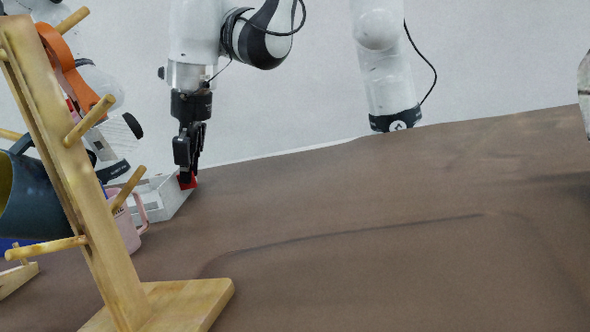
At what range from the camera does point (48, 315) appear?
587 millimetres

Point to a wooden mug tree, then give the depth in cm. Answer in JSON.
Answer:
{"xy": [135, 304], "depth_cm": 46.8}

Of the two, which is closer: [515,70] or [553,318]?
[553,318]

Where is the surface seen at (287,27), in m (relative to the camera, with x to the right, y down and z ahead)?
(-0.013, -0.239, 0.776)

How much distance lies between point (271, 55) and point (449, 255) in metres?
0.456

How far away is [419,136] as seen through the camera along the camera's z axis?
87.4 cm

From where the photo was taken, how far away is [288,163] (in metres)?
0.947

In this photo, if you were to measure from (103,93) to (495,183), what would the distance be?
3.367 feet

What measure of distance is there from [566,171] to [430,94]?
0.891 metres

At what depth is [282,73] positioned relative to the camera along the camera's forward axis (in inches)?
60.86

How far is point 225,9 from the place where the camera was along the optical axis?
0.806 metres

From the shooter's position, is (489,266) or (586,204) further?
(586,204)

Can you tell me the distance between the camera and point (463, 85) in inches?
55.36

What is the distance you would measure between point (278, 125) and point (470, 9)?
0.717 m

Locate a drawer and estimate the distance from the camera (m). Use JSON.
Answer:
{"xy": [175, 197], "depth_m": 0.852}

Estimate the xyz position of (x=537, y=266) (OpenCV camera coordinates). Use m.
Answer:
(0.226, 0.093, 0.421)

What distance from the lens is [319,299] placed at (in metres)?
0.454

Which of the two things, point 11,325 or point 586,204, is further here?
point 11,325

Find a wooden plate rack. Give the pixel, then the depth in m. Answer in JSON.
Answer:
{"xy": [27, 268], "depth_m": 0.715}

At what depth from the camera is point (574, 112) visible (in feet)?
2.586
